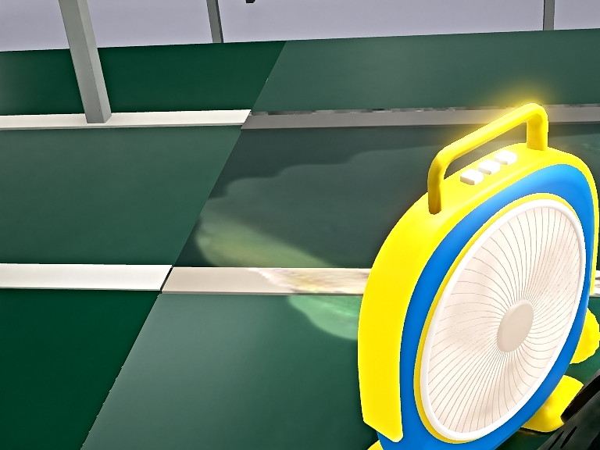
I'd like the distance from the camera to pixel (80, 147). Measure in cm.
150.3
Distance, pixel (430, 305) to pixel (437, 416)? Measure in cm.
10.5
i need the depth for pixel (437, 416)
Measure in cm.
70.4
